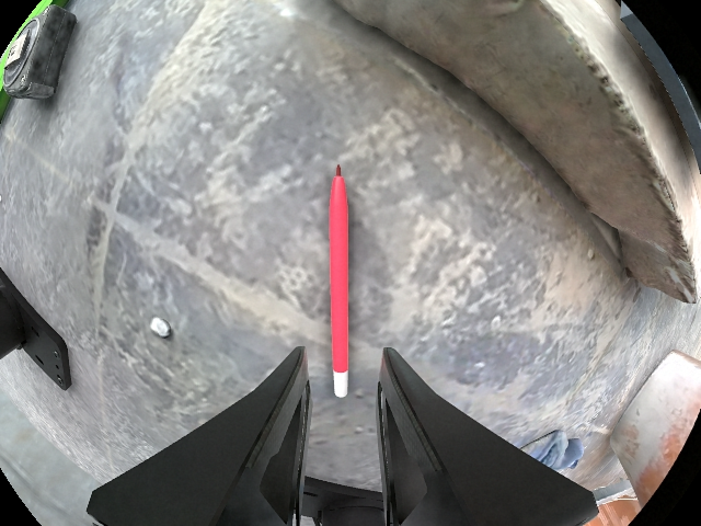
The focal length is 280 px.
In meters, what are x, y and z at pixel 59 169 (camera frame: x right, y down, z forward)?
(-0.208, -0.067, 0.113)

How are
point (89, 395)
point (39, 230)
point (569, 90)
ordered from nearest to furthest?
point (569, 90), point (39, 230), point (89, 395)

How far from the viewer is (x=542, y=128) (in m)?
0.105

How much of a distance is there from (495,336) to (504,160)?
0.109 m

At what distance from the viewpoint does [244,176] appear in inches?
5.04

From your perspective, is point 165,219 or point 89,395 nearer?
point 165,219

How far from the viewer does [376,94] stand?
120mm

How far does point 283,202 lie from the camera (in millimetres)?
132

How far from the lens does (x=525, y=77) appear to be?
0.081 m

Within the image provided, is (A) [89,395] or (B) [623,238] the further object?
(A) [89,395]

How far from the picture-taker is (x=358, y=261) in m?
0.142

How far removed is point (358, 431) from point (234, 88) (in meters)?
0.228

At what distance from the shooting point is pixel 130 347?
15.1 centimetres

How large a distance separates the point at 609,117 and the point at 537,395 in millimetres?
213

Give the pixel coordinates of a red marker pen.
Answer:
(338,241)

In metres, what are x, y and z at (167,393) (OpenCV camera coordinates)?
(-0.138, 0.098, 0.162)

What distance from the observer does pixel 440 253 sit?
144mm

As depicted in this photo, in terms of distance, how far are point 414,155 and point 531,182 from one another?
0.244 ft
